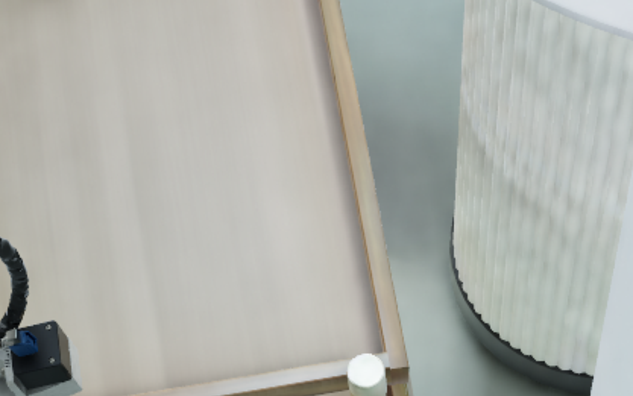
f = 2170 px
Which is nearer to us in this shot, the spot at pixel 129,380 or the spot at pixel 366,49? the spot at pixel 129,380
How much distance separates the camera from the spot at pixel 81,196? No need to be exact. 5 ft
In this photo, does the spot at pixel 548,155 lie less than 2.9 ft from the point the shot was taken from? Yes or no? no
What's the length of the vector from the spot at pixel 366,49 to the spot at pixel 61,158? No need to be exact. 3 ft
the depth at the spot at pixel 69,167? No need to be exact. 5 ft
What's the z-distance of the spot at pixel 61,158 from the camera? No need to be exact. 5 ft
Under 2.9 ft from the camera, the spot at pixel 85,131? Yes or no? no
